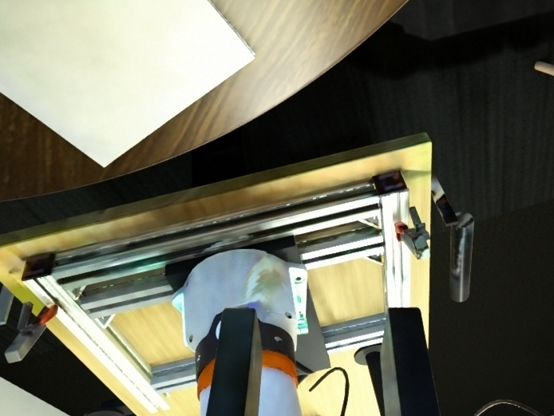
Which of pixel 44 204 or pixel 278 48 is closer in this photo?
pixel 278 48

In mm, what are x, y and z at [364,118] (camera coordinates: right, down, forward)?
(281, -286, 1631)

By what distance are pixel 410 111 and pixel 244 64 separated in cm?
142.6

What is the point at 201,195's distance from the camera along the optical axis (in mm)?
670

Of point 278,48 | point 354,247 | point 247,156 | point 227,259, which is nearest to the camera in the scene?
point 278,48

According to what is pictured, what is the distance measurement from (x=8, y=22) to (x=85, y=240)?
465mm

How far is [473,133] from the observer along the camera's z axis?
1725 mm

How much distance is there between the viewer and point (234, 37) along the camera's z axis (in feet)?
0.936

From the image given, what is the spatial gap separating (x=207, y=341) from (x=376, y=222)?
0.274 meters

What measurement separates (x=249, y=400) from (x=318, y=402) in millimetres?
1094

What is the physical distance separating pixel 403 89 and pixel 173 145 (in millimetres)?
1355

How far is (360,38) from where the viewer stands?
297mm

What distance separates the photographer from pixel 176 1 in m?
0.270

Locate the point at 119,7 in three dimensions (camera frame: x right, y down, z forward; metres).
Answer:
(-0.079, -0.101, 0.269)

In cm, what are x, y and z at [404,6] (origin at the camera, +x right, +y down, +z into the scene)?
(34.6, -54.5, 137.9)

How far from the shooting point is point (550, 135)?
1.769 metres

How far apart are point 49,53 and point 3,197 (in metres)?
0.116

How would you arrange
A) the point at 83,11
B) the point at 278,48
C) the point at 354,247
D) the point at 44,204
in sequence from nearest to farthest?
the point at 83,11 < the point at 278,48 < the point at 354,247 < the point at 44,204

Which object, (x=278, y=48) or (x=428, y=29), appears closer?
(x=278, y=48)

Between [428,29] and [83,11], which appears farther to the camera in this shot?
[428,29]

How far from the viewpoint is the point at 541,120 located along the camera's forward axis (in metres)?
1.714

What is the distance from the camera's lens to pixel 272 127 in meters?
1.618

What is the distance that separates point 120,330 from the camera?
2.772ft
